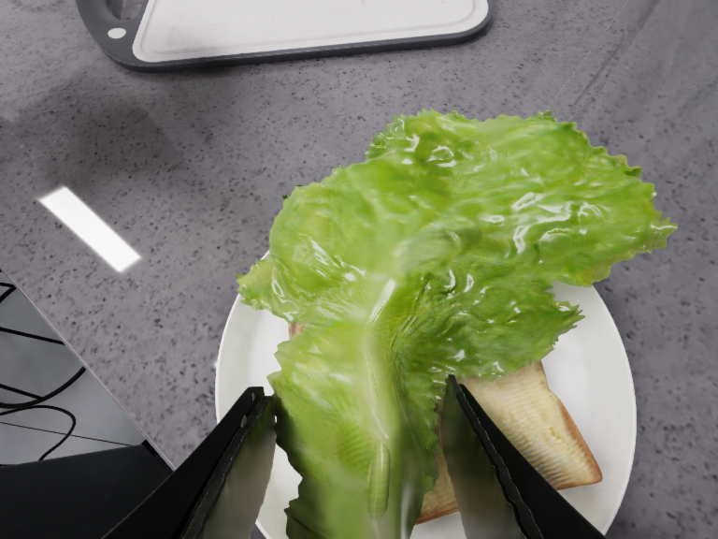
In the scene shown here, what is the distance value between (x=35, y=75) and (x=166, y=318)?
0.274 metres

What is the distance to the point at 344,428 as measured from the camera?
0.091m

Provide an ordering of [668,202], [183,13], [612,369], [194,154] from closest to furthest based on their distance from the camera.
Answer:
1. [612,369]
2. [668,202]
3. [194,154]
4. [183,13]

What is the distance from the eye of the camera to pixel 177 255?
197mm

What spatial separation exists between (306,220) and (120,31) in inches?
12.06

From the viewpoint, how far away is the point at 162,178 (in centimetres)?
22.2

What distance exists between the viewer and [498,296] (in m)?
0.104

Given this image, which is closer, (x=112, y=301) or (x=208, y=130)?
(x=112, y=301)

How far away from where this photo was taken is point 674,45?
23.8 cm

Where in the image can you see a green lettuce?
[381,347]

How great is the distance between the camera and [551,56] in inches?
9.54

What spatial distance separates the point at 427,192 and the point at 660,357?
14.4 centimetres

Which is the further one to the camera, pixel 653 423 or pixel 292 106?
pixel 292 106

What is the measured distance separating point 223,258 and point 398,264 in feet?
0.422

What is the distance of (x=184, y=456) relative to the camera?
0.505 feet

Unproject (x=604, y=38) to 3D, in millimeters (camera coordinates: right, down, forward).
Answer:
(187, -176, 246)

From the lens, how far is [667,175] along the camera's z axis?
0.643 feet

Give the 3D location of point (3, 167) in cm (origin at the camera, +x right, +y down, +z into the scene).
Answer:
(-26.1, -7.5, 23.6)
